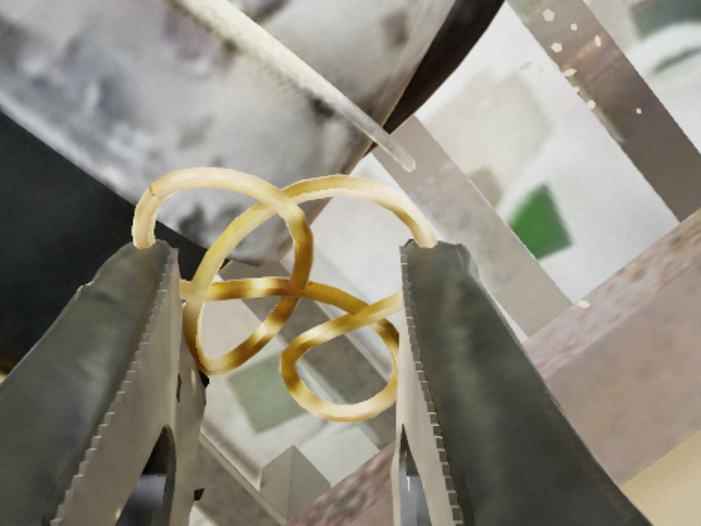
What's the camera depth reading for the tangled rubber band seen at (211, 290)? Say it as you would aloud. eighty-eight millimetres
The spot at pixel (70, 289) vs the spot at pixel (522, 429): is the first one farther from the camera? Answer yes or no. yes
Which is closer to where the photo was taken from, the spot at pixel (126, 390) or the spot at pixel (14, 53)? the spot at pixel (126, 390)
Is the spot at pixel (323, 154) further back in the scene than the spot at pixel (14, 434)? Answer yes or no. yes
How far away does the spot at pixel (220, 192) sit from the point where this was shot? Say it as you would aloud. one hundred forty-two millimetres
